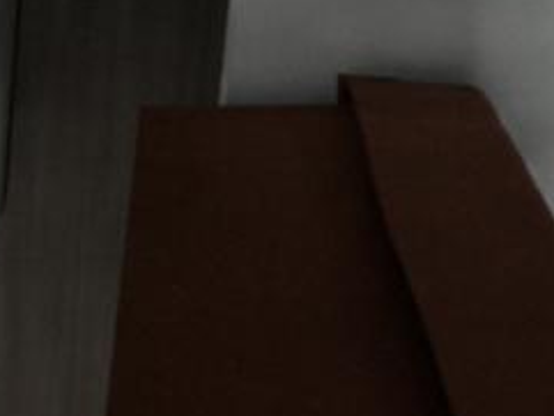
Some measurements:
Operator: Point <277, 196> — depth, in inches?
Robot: 14.7 in.
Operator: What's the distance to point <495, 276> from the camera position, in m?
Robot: 0.312 m.
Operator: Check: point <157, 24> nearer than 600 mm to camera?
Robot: No.
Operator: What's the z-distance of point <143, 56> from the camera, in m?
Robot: 1.217 m.
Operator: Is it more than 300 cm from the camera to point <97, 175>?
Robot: No.
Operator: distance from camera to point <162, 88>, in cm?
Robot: 123.9 cm.
